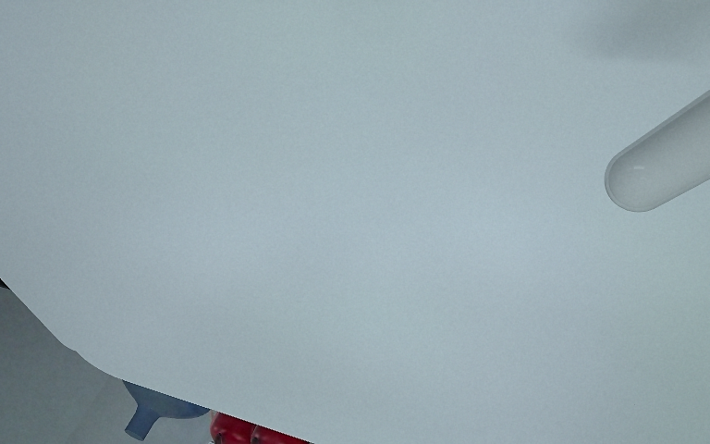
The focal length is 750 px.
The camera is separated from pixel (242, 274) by 405 millimeters.
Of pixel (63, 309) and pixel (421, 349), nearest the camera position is pixel (421, 349).
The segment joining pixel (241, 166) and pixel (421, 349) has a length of 138 millimeters.
